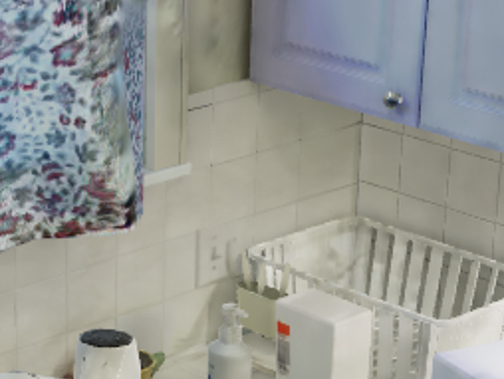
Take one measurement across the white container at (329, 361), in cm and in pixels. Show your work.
Physical size ≈ 15.3 cm
Edge pixels: (275, 361), (368, 361)
Apparent size = 368 - 275 = 93 px
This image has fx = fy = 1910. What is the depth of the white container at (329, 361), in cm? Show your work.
Depth = focal length * physical size / apparent size = 1910 * 15.3 / 93 = 314.2 cm
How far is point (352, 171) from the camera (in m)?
3.597
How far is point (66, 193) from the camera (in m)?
3.049
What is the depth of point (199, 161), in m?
3.330
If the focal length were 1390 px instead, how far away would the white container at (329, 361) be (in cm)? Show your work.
Depth = focal length * physical size / apparent size = 1390 * 15.3 / 93 = 228.7 cm
